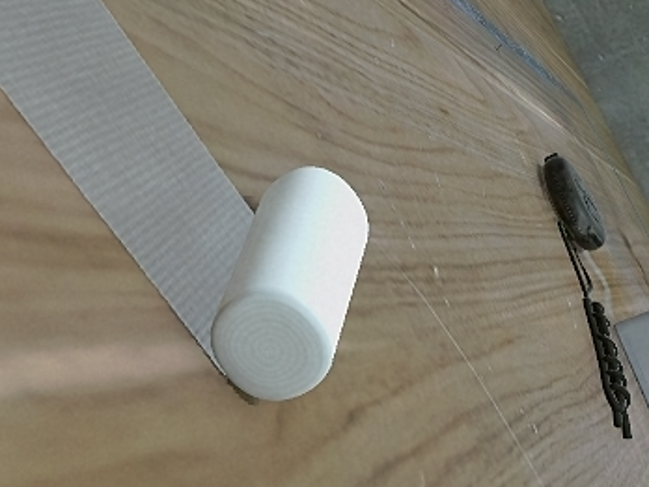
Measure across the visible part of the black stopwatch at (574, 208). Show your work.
Real size ≈ 7.3 cm
Opposite edges: (548, 155), (595, 249)
Apparent size = √((595 - 548)² + (249 - 155)²) = 105 px
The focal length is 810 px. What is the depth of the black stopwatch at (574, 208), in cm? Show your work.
Distance = focal length · real size / apparent size = 810 · 7.3 / 105 = 56.3 cm
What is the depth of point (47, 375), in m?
0.128
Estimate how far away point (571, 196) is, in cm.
52.8
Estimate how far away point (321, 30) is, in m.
0.316
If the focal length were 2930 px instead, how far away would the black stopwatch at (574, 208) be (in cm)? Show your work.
Distance = focal length · real size / apparent size = 2930 · 7.3 / 105 = 203.7 cm
